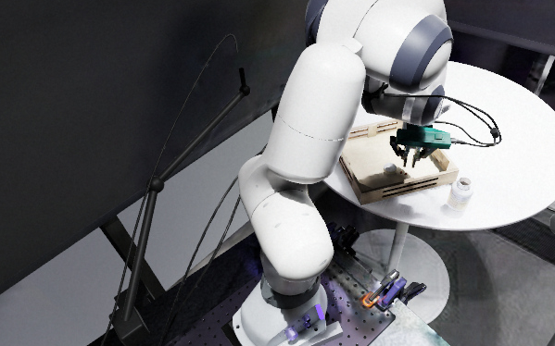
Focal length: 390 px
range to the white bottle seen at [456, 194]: 101.3 centimetres
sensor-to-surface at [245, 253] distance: 107.4 centimetres
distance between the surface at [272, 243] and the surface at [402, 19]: 36.1 centimetres
